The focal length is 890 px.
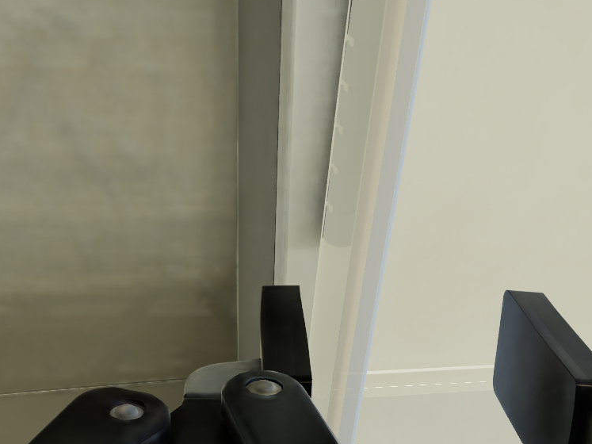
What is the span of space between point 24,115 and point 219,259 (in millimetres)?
142

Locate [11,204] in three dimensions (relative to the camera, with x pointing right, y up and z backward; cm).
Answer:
(-15.9, 1.0, -49.4)

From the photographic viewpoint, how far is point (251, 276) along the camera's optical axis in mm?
464

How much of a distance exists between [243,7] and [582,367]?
320 millimetres

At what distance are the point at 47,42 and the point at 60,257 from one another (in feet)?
0.43

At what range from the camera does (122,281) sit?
534 millimetres

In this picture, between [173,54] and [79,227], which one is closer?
[173,54]

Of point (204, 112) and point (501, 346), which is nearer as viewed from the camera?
point (501, 346)

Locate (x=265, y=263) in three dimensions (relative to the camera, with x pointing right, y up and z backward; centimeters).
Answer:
(-1.3, -1.9, -39.9)

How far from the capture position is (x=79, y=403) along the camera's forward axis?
0.12m

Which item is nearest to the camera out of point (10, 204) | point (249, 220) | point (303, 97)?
point (303, 97)

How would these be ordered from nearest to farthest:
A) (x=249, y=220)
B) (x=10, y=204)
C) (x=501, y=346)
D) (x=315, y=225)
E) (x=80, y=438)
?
1. (x=80, y=438)
2. (x=501, y=346)
3. (x=315, y=225)
4. (x=249, y=220)
5. (x=10, y=204)

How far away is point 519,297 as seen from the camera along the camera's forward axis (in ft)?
0.53

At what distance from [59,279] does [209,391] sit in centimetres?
41.6

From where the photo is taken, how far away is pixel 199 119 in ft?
1.58

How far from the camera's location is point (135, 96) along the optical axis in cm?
46.9

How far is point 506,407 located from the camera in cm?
16.5

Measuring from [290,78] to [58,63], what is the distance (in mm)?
200

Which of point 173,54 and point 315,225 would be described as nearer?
point 315,225

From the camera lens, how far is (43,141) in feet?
1.56

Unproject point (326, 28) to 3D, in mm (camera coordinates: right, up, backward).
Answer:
(10, 62, -288)

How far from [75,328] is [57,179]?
0.11m

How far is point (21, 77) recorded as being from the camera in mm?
455
